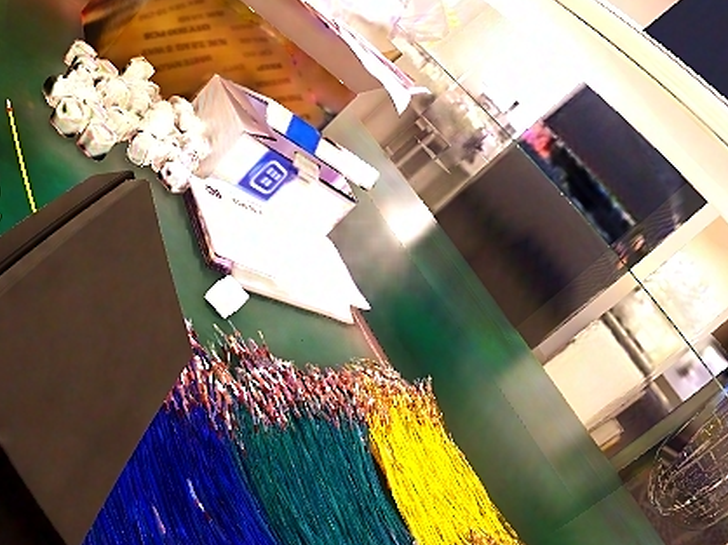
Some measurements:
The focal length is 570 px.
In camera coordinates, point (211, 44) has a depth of 0.574 m.
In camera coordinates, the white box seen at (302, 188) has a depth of 0.606 m.
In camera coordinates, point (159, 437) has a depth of 0.277 m.
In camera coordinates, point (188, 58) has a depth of 0.578 m.
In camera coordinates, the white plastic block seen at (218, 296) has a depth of 0.430 m.
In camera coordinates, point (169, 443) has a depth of 0.279 m.
